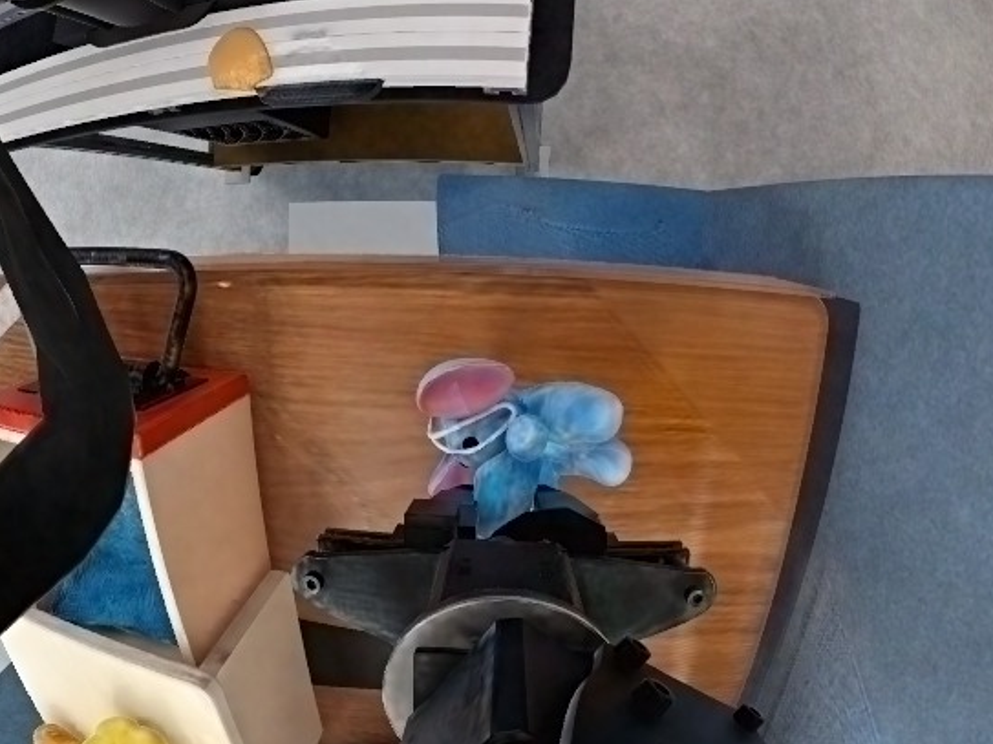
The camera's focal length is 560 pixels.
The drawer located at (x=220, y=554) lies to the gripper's left.
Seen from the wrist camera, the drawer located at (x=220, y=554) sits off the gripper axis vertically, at 3.8 centimeters down.
